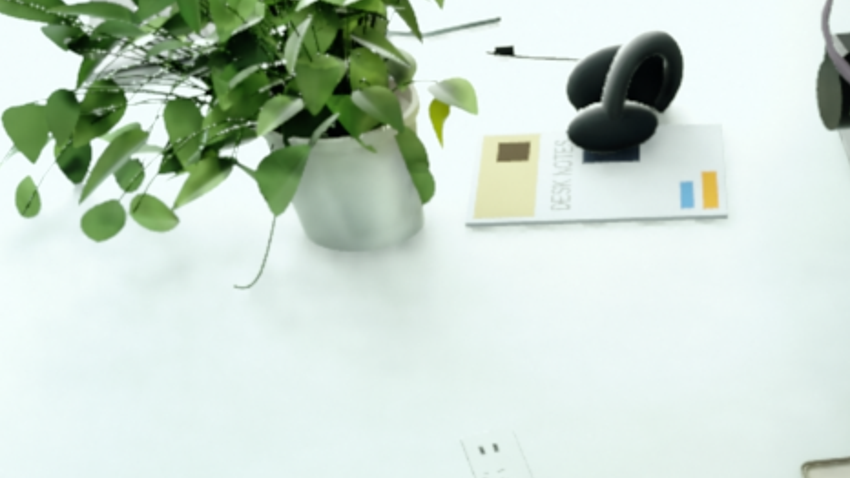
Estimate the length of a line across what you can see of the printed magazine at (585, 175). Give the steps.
True span ≈ 25.6 cm
Endpoints: (471, 180), (723, 170)
Span in pixels = √((723 - 471)² + (180 - 170)²) = 252 px
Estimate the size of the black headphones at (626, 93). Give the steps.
True span ≈ 12.5 cm
Endpoints: (576, 113), (683, 71)
Span in pixels = √((683 - 576)² + (113 - 71)²) = 115 px
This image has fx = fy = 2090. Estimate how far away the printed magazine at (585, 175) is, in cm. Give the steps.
Distance from the camera = focal length · true span / span in pixels = 2090 · 25.6 / 252 = 212.3 cm
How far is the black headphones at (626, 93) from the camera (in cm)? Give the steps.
Distance from the camera = focal length · true span / span in pixels = 2090 · 12.5 / 115 = 227.2 cm
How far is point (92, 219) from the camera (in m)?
2.004
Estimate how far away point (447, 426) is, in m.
1.807
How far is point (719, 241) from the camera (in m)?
2.003
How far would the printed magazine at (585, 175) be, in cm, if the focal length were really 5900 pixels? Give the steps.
Distance from the camera = focal length · true span / span in pixels = 5900 · 25.6 / 252 = 599.4 cm
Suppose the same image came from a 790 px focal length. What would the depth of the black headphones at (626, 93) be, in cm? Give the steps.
Distance from the camera = focal length · true span / span in pixels = 790 · 12.5 / 115 = 85.9 cm
